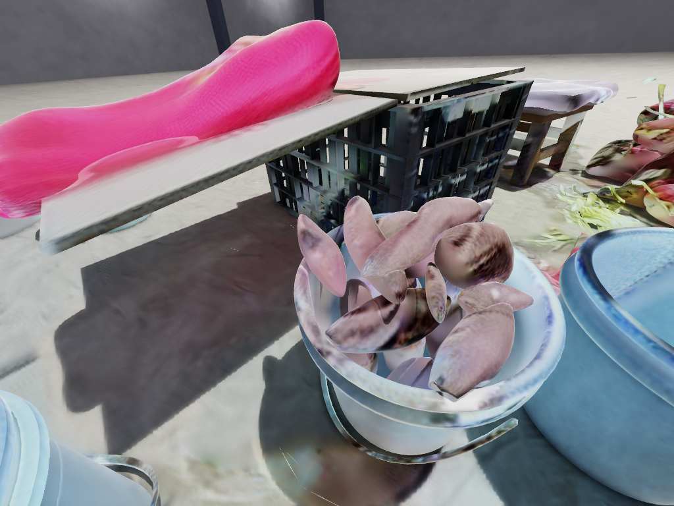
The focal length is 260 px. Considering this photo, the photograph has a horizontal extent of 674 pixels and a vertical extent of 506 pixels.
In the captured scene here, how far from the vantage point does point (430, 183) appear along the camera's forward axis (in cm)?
39.5

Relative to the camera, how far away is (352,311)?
18.7 centimetres

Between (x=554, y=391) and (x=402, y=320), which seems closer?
(x=402, y=320)

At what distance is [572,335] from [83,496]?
0.399 meters

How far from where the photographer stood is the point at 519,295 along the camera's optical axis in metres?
0.194

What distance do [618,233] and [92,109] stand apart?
1.943ft

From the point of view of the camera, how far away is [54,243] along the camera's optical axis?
0.470 ft

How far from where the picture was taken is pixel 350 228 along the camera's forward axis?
221 mm

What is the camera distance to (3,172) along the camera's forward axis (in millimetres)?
196

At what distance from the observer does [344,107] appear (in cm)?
27.3

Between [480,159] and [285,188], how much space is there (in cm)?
44.4

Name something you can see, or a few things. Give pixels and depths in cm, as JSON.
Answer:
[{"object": "flat rectangular board", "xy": [126, 186], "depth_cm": 18.8}, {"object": "sweet potato", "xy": [479, 261], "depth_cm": 17.7}, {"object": "wooden stool", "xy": [557, 95], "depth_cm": 63.2}]

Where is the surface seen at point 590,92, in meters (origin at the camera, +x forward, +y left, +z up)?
(0.624, -0.616, 0.389)

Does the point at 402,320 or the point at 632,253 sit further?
the point at 632,253

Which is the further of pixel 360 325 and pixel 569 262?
pixel 569 262

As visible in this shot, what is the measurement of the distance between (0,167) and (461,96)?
473 millimetres

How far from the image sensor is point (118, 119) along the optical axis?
29.4cm

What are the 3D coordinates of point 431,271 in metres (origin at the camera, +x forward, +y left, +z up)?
(0.180, -0.066, -0.013)
